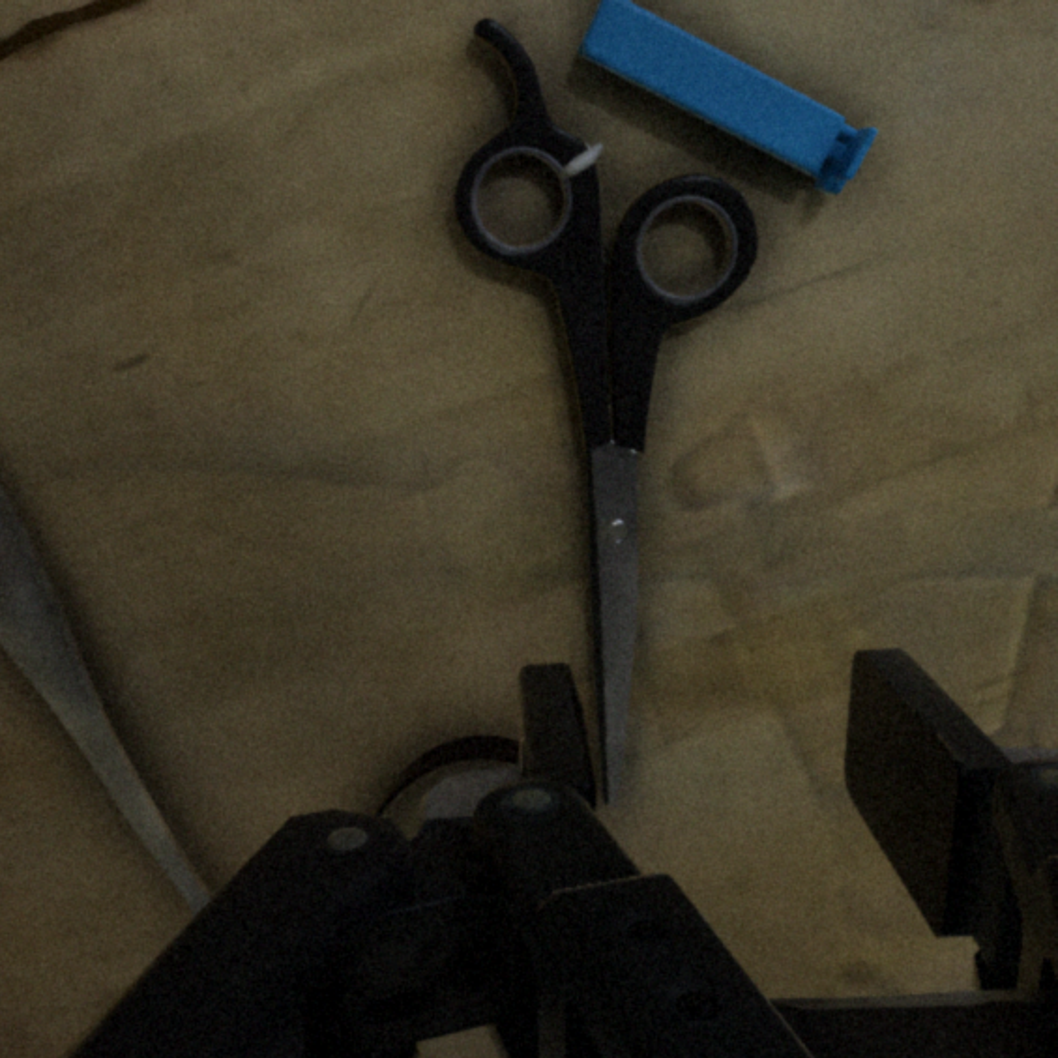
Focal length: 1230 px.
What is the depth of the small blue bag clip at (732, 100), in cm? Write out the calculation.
Real size ≈ 5.8 cm
Opposite edges: (588, 25), (859, 166)
Size in the image = sqrt((859 - 588)^2 + (166 - 25)^2) = 305 px
Depth = focal length * real size / size in the image = 1230 * 5.8 / 305 = 23.4 cm
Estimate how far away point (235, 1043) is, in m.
0.09
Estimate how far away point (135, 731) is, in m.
0.29
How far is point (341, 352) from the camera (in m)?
0.26
